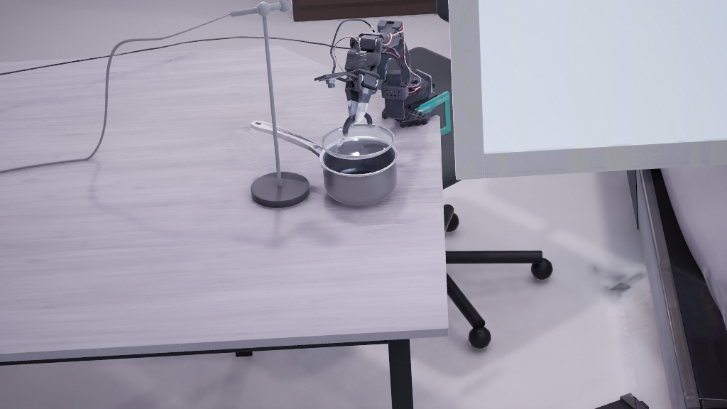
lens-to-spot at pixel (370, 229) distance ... 447 centimetres
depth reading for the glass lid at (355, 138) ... 451 centimetres
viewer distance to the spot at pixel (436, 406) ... 521 centimetres
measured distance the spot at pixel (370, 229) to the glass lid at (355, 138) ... 19 centimetres
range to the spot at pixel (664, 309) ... 515 centimetres
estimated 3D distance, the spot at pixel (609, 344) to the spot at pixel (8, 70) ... 153 centimetres
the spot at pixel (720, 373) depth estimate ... 485 centimetres
